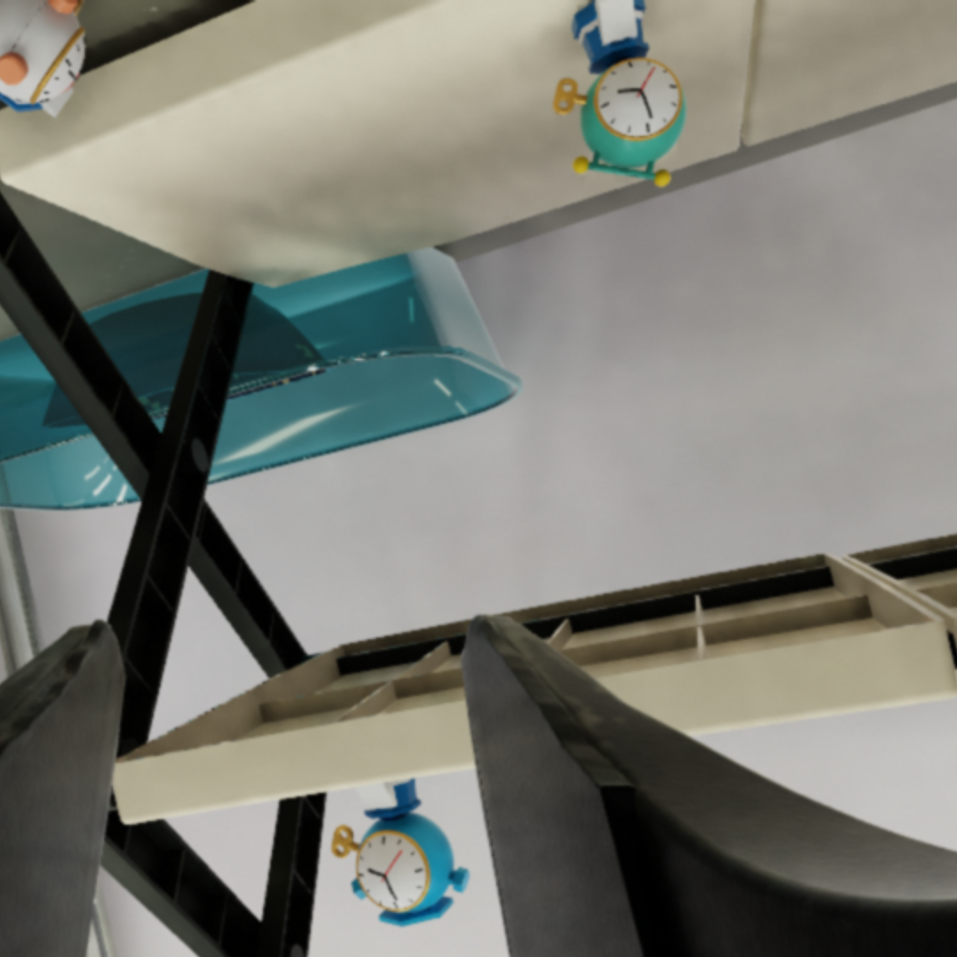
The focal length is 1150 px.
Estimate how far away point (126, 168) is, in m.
0.366
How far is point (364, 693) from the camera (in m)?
0.441
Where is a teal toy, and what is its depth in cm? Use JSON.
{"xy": [645, 131], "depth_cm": 31.9}
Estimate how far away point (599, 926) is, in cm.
9.0
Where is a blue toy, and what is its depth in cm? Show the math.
Location: (392, 851)
Opposite edges: (355, 877), (440, 828)
Size in pixels = sqrt((440 - 355)^2 + (877 - 828)^2) = 98 px
Real size: about 3.0 cm
Depth = focal length * real size / size in pixels = 1150 * 3.0 / 98 = 35.2 cm
